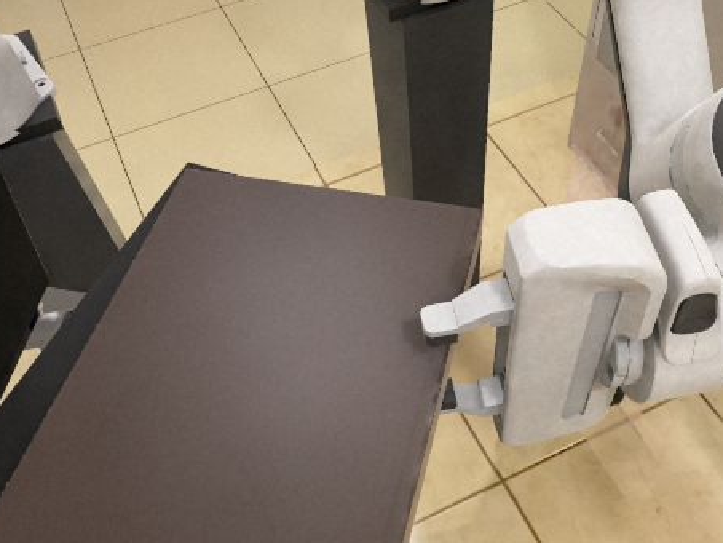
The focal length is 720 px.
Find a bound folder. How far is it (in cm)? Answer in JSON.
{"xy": [206, 494], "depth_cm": 37.6}
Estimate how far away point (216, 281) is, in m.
0.454
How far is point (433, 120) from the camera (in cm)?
112.7
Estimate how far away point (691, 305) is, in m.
0.359
